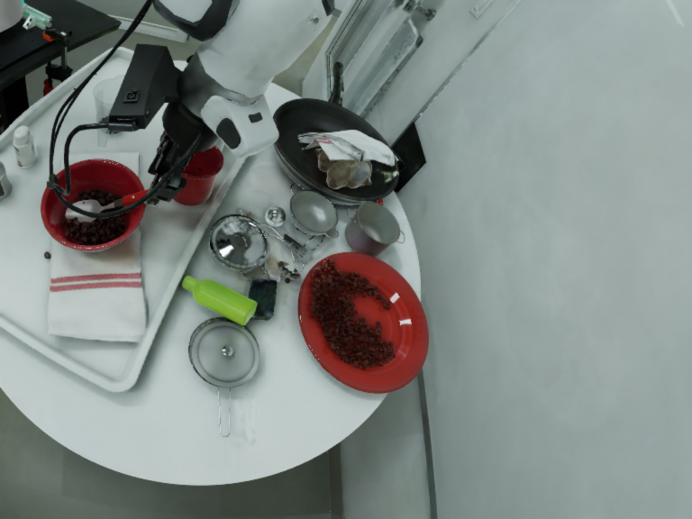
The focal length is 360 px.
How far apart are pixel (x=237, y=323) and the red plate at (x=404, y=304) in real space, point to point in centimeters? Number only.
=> 32.4
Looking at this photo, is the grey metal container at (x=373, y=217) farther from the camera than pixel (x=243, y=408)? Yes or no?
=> yes
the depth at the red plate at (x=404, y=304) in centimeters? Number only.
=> 67.3
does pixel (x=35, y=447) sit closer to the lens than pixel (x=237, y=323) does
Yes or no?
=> no
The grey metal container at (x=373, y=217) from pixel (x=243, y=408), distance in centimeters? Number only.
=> 44.6
